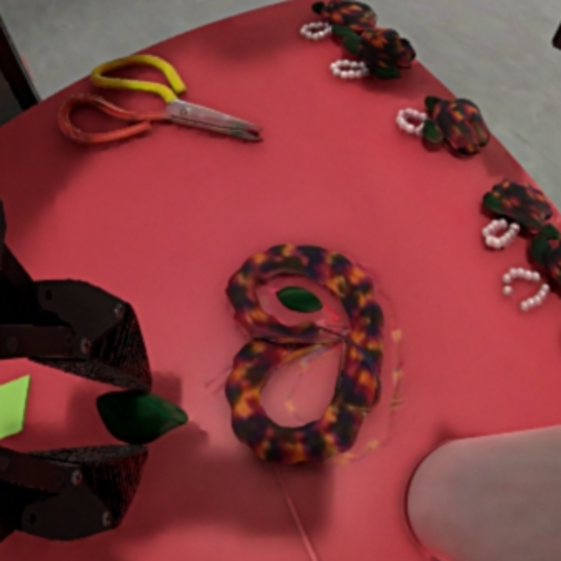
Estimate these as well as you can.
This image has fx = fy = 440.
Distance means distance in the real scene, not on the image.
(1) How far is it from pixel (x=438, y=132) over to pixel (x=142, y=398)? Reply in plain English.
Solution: It's about 30.7 cm.
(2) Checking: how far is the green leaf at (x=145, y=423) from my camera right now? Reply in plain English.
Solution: 18.2 cm or so.
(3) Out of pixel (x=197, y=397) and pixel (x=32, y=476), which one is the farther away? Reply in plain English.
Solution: Pixel (x=197, y=397) is the more distant one.
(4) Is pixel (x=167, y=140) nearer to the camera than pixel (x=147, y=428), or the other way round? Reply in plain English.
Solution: Pixel (x=147, y=428), it seems.
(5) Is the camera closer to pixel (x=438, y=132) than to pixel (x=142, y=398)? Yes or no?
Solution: No
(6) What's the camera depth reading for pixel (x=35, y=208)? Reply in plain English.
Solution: Approximately 32.2 cm.
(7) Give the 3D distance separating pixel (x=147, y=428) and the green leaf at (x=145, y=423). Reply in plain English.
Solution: About 0.2 cm.
